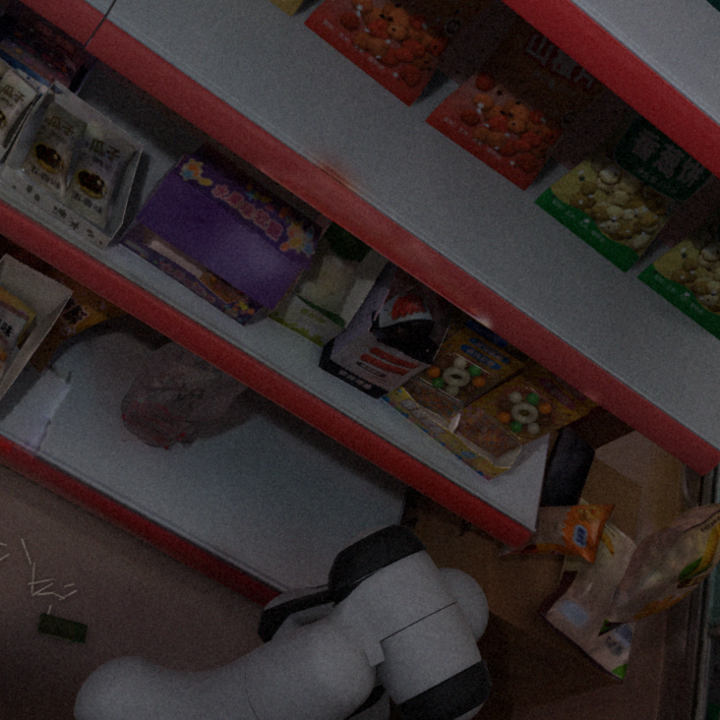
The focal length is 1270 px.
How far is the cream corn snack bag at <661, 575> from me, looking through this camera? 1.83 m.
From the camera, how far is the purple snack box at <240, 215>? 1.57 m.
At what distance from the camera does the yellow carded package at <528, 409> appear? 1.74 m.
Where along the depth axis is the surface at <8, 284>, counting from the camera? 1.84 m.
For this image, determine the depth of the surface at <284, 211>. 1.60 m.
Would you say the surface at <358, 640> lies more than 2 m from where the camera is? No.
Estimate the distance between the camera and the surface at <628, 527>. 2.15 m.
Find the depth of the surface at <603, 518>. 1.91 m.
